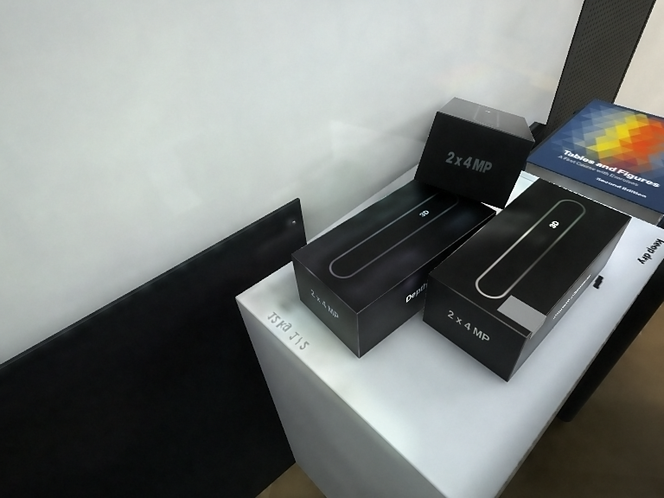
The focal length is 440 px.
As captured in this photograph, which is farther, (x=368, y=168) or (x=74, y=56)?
(x=368, y=168)

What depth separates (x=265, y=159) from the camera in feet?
1.56

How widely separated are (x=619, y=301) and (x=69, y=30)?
1.812ft

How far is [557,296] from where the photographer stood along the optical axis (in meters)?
0.38

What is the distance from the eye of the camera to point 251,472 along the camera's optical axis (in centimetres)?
77.8

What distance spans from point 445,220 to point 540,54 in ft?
1.50

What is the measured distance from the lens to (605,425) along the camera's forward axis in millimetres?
899

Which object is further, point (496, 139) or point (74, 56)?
point (496, 139)

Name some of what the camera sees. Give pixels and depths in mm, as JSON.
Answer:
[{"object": "small black box", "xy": [461, 137], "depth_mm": 450}]

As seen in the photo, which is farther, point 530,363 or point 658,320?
point 658,320

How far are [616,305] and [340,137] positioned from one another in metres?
0.36

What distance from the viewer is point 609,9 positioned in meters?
0.79

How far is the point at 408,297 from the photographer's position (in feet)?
1.42

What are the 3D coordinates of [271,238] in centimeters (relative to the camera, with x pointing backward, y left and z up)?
(-49.2, 6.8, 1.2)

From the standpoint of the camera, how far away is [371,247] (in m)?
0.44

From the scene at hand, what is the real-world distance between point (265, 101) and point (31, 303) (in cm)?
28.5

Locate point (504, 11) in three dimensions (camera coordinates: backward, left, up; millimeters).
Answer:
(-602, -238, 327)

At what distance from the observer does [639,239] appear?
1.712ft
